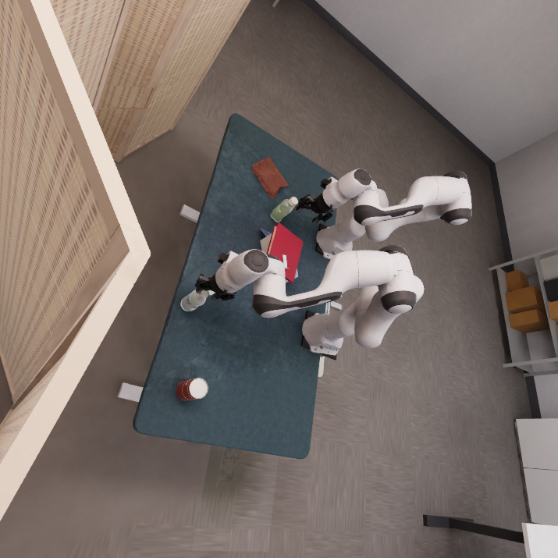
> camera to the red book near [281, 239] distance pls
1) 2.39 metres
2) 1.61 metres
2
> Please tell me whether the surface at [365, 411] or the reddish-brown cloth near [271, 183] is farther from the camera.
1) the surface at [365, 411]
2) the reddish-brown cloth near [271, 183]
1
> depth from camera for the red can near [195, 385]
1) 1.22 metres
2) 1.82 metres
1
> What is the direct line distance between the red can near [195, 385] and the reddish-brown cloth near [271, 183]?
1) 1.05 metres
2) 1.94 metres
1
> Checking: how far is the surface at [186, 216] from my camera right now?
1) 2.37 metres
2) 0.54 metres
3) 1.13 metres
4) 4.98 metres
1
